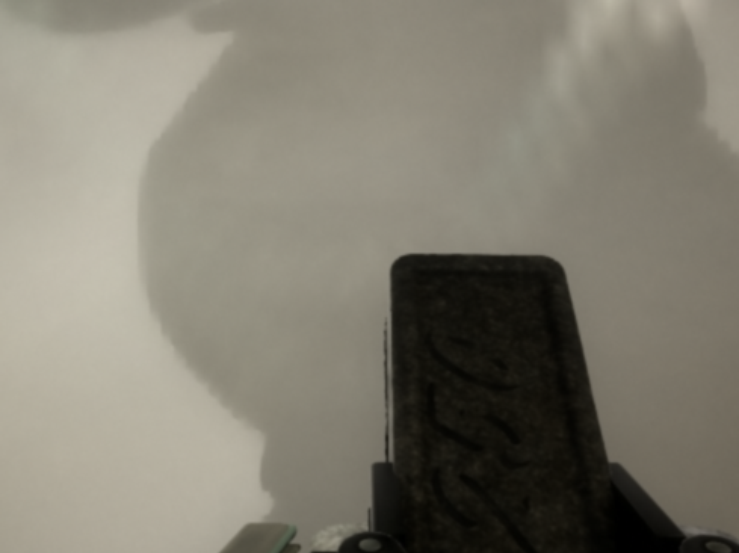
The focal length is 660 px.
* **true distance the spot at pixel (636,512) to the spot at pixel (442,381):** 2.1 in
* **d(the spot at pixel (493,257), the spot at pixel (455,366)):** 1.5 in
* **dist the spot at pixel (413,333) to the spot at pixel (435,549):** 2.2 in
* **range to the spot at pixel (493,257):** 7.6 in
* **less depth (the spot at pixel (636,512) vs the spot at pixel (434,316)):** the spot at pixel (636,512)
